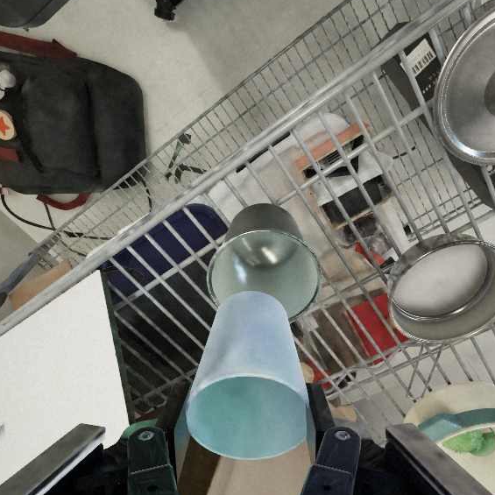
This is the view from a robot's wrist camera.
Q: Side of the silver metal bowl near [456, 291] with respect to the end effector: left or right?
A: right
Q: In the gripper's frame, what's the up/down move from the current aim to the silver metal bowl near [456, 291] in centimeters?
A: 1.2 cm up
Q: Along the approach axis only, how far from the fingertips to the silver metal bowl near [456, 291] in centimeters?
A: 16.6 cm
